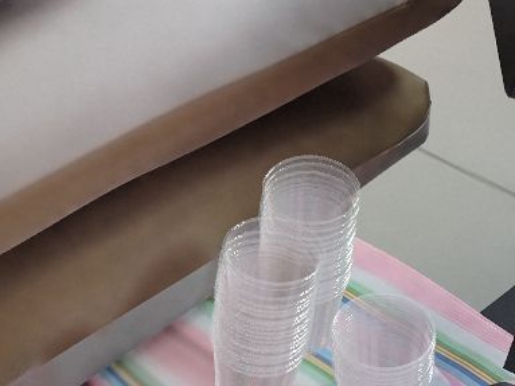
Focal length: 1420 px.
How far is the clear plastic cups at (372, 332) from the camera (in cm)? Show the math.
Real size ≈ 6.7 cm
Edges: (331, 332), (435, 332)
Size in pixels = 435 − 331 = 104 px
Distance = focal length × real size / size in pixels = 1420 × 6.7 / 104 = 91.5 cm
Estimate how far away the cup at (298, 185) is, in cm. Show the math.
Real size ≈ 6.7 cm
Edges: (266, 174), (356, 206)
Size in pixels = √((356 − 266)² + (206 − 174)²) = 96 px
Distance = focal length × real size / size in pixels = 1420 × 6.7 / 96 = 99.1 cm
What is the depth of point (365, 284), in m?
1.108
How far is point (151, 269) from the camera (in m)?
1.030
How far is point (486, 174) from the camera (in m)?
1.934
